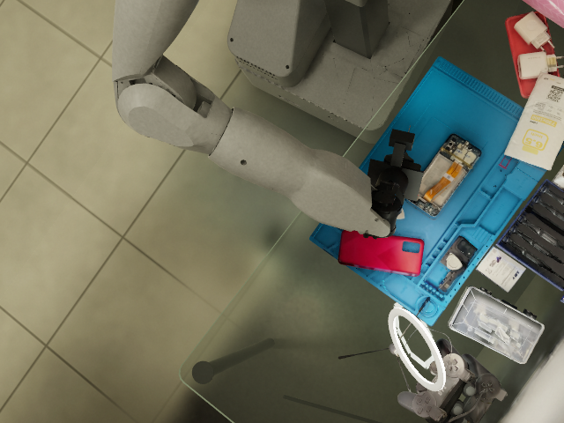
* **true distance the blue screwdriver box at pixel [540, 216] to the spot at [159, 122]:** 0.77m
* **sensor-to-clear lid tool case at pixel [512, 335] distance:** 1.28m
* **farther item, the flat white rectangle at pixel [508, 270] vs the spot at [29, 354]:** the spot at [29, 354]
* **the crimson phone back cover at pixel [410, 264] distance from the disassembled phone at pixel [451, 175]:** 0.20m
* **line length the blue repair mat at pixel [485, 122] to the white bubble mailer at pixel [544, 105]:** 0.12m
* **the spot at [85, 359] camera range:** 2.25m
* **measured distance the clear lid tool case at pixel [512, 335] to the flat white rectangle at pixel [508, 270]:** 0.13m
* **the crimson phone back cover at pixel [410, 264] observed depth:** 1.36m
